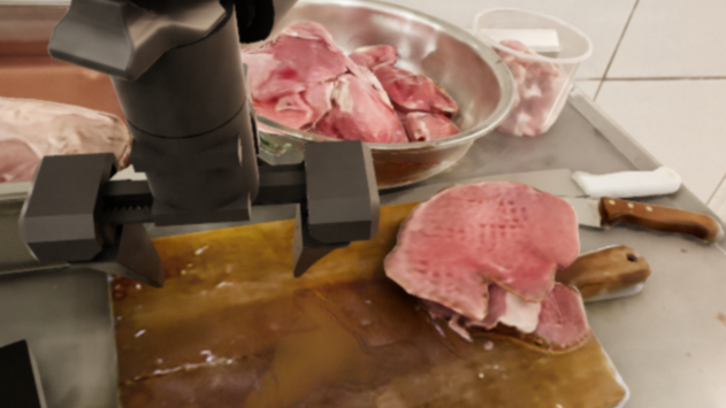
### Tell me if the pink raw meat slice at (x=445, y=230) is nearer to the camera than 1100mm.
yes

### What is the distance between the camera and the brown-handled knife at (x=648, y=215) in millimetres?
612mm

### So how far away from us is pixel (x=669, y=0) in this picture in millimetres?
912mm

